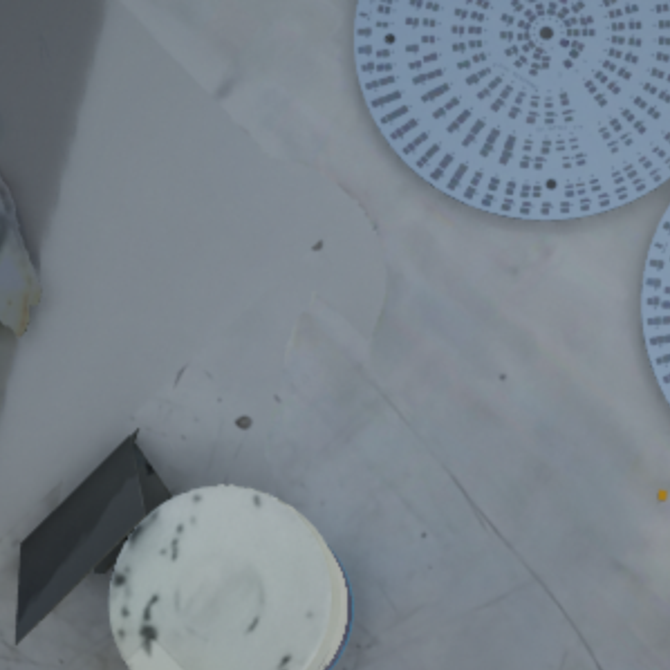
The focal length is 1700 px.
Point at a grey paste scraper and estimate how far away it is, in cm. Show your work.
Location: (108, 498)
Opposite edges: (51, 511), (109, 569)
Apparent span = √((109 − 51)² + (569 − 511)²) = 82 px
Actual span ≈ 2.6 cm
Depth = focal length × actual span ÷ apparent span = 1700 × 2.6 ÷ 82 = 53.9 cm
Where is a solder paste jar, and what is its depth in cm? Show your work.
Location: (198, 615)
Opposite edges: (108, 599), (340, 599)
Apparent span = 340 − 108 = 232 px
Actual span ≈ 6.3 cm
Depth = focal length × actual span ÷ apparent span = 1700 × 6.3 ÷ 232 = 46.2 cm
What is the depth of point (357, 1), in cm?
57.2
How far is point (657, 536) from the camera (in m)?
0.533
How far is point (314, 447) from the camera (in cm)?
54.4
